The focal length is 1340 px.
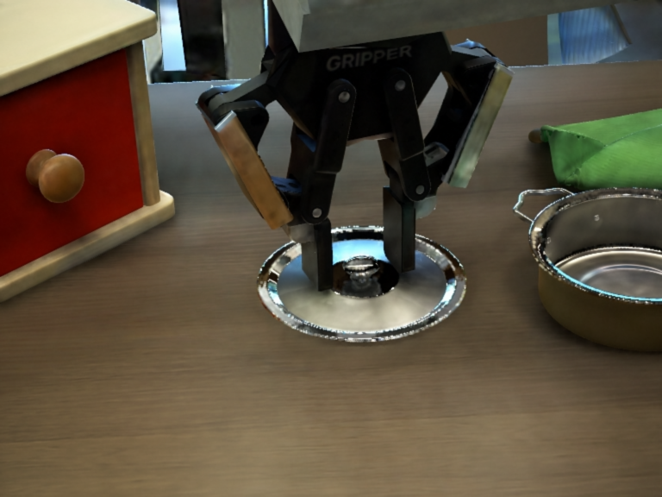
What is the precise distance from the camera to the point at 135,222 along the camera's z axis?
2.205 ft

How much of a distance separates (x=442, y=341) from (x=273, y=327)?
0.250ft

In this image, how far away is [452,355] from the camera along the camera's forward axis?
0.584 metres

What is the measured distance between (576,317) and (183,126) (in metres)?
0.293

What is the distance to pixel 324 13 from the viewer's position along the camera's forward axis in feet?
1.470

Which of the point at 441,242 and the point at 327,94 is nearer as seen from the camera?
the point at 327,94

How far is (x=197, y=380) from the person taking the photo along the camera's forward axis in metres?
0.574

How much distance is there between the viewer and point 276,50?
55.5 centimetres

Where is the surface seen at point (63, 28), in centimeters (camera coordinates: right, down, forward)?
(-12.4, -10.2, 62.2)

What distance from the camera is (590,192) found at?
0.640m

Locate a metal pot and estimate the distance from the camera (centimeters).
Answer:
(592,277), 63.2 centimeters

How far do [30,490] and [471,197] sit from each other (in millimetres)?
292

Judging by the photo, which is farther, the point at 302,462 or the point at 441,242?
the point at 441,242

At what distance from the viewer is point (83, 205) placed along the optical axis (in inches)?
25.56

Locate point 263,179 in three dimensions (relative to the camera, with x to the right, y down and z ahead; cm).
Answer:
(-2.9, -2.9, 56.8)

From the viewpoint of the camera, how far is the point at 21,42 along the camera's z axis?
60.9cm

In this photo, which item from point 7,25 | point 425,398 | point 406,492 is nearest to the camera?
point 406,492

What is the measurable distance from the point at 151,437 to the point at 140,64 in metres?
0.194
